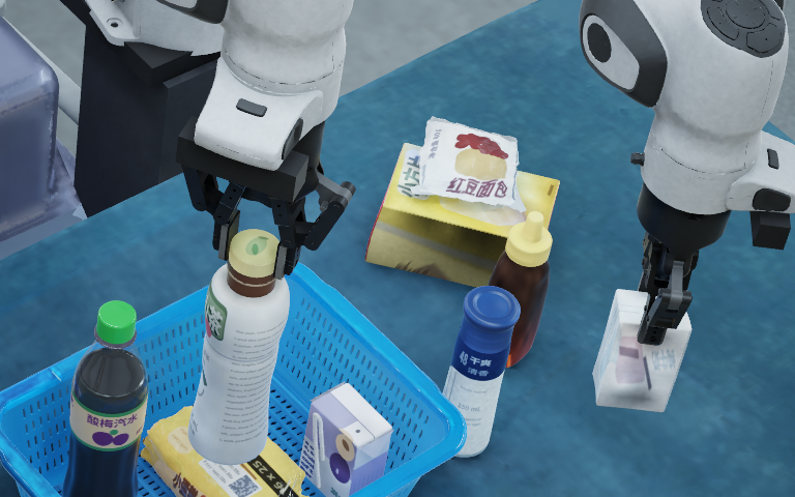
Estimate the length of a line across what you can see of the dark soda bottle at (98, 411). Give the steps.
Actual size ≈ 6.1 cm
Edges: (70, 409), (144, 416)
Size in pixels = √((144 − 70)² + (416 − 409)²) = 74 px
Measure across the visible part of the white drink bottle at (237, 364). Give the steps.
Actual size ≈ 5.7 cm
Edges: (201, 358), (273, 370)
Size in pixels = √((273 − 201)² + (370 − 358)²) = 73 px
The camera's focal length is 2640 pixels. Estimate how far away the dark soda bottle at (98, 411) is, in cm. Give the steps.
Depth = focal length × actual size ÷ size in pixels = 2640 × 6.1 ÷ 74 = 217.6 cm
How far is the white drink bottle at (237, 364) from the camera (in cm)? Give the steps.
Depth = focal length × actual size ÷ size in pixels = 2640 × 5.7 ÷ 73 = 206.1 cm
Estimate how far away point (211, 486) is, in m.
2.238
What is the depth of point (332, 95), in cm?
188.9
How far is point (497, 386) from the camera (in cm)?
231.4
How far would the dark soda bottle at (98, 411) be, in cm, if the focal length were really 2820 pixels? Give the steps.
Depth = focal length × actual size ÷ size in pixels = 2820 × 6.1 ÷ 74 = 232.5 cm
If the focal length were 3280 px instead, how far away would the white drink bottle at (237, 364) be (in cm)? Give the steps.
Depth = focal length × actual size ÷ size in pixels = 3280 × 5.7 ÷ 73 = 256.1 cm
